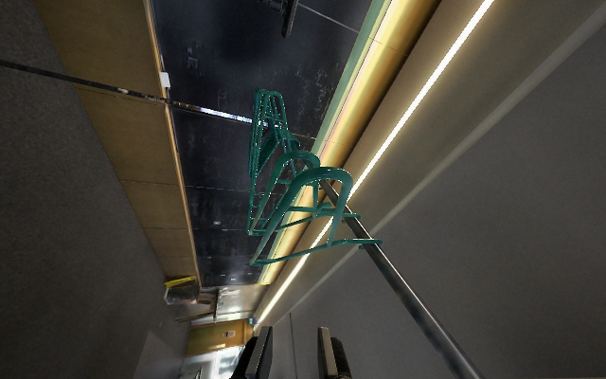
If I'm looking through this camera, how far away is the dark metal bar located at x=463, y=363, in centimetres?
19.1 cm or so.
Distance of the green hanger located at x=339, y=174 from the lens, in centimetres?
It's 11.4 cm away.
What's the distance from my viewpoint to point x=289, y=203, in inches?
Roughly 5.5 in from the viewpoint.
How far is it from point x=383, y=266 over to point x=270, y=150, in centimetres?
Looks like 75.0 cm.
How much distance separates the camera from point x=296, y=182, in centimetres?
11.8 cm from the camera.
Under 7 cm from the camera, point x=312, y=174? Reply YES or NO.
NO
